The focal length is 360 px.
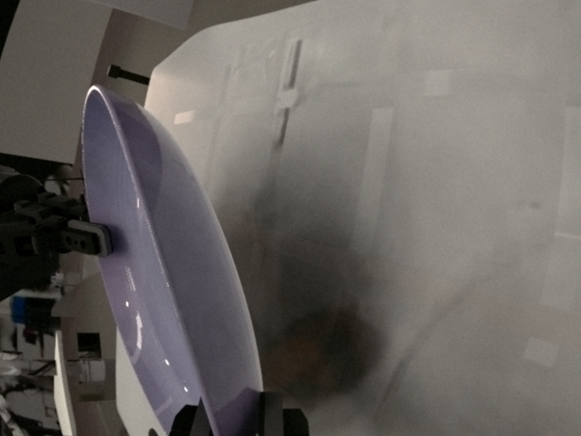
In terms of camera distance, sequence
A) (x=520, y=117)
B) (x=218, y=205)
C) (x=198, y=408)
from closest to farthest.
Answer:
(x=198, y=408)
(x=520, y=117)
(x=218, y=205)

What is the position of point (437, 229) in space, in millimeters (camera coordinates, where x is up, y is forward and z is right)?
(-5, 141, 61)

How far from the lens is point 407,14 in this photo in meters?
0.15

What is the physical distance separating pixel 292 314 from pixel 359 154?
0.10m

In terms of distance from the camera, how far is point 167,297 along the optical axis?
7.12 inches

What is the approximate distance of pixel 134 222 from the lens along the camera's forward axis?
21.4 centimetres

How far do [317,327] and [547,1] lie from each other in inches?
7.63

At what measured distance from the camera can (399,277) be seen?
0.501 ft

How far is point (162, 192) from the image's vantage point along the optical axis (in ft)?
0.27

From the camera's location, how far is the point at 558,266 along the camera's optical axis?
10.0cm

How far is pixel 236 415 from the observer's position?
8.3 cm

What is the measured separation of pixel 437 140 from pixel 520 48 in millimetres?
55

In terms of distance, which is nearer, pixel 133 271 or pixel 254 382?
pixel 254 382

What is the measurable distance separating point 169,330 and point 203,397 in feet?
0.45

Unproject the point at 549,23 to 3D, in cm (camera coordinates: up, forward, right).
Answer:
(7.6, 10.0, 10.5)

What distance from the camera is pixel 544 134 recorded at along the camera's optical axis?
4.19 inches

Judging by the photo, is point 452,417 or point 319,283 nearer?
point 452,417

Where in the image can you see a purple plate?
[177, 318]
